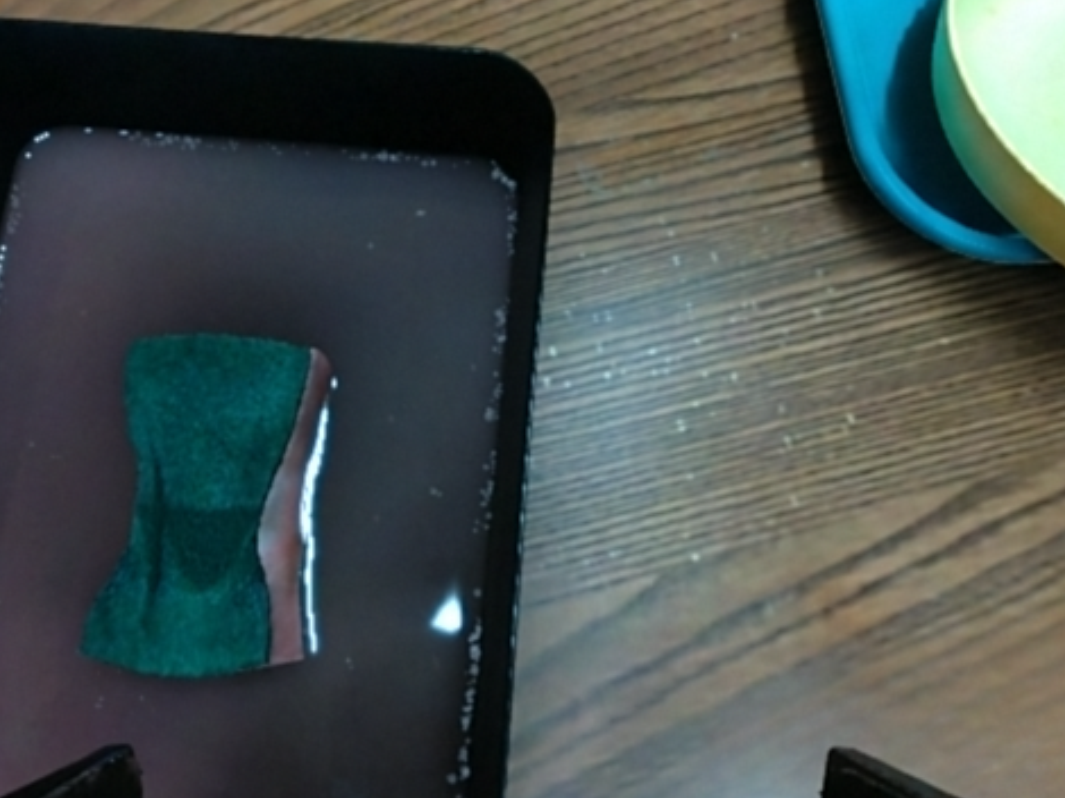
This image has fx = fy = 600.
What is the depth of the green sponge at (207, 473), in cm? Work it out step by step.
Real size ≈ 9.3 cm
Opposite edges: (188, 677), (221, 335)
Apparent size = √((221 − 188)² + (677 − 335)²) = 344 px
Distance = focal length × real size ÷ apparent size = 600 × 9.3 ÷ 344 = 16.2 cm
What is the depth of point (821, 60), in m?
0.217
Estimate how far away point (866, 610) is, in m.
0.184
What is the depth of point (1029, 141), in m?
0.191
